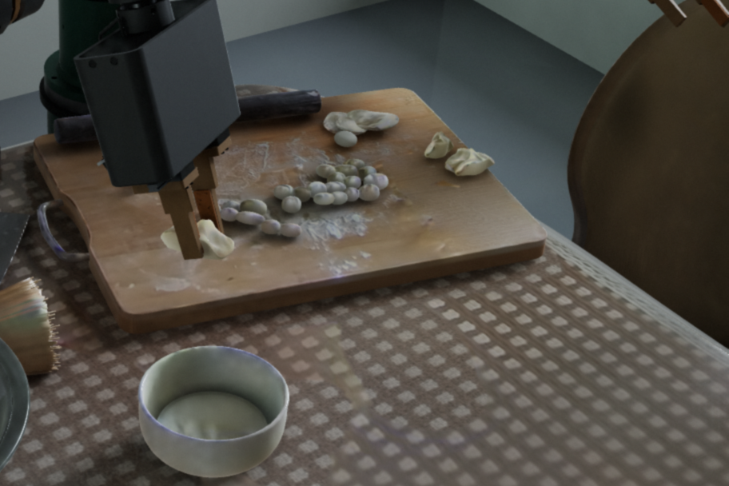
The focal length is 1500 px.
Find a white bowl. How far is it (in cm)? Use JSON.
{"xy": [211, 386], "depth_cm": 112.6}
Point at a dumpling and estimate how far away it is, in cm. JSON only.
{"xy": [209, 234], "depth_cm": 103.5}
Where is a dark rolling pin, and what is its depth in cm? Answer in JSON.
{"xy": [255, 104], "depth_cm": 145.2}
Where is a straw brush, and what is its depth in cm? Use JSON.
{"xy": [6, 315], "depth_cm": 112.6}
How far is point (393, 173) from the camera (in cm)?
140.9
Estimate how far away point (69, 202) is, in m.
1.328
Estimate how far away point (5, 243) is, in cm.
128.1
